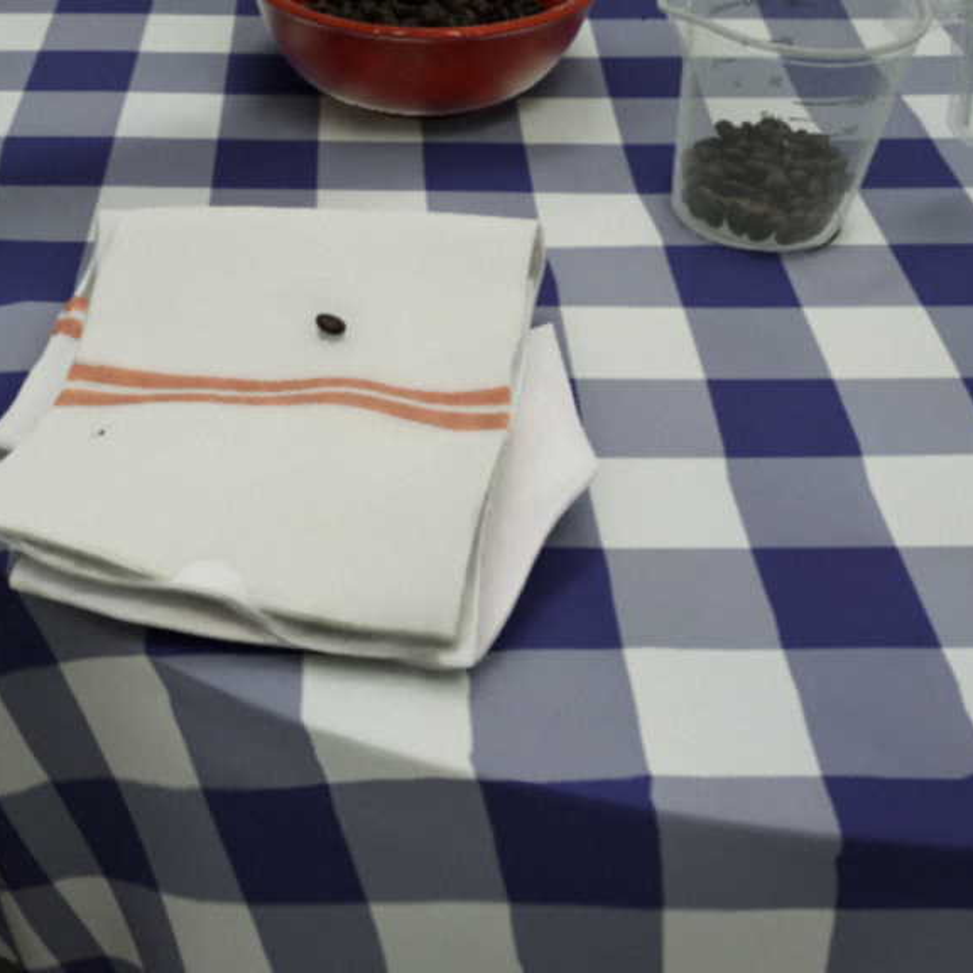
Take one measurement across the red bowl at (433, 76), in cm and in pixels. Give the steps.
Actual size ≈ 11.4 cm
Opposite edges: (287, 59), (559, 59)
Apparent size = 559 - 287 = 272 px
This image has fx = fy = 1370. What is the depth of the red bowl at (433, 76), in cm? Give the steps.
Depth = focal length · actual size / apparent size = 1370 · 11.4 / 272 = 57.4 cm
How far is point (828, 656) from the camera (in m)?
0.369
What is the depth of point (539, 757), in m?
0.344
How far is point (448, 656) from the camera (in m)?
0.354
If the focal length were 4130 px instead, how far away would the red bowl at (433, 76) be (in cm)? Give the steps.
Depth = focal length · actual size / apparent size = 4130 · 11.4 / 272 = 173.1 cm
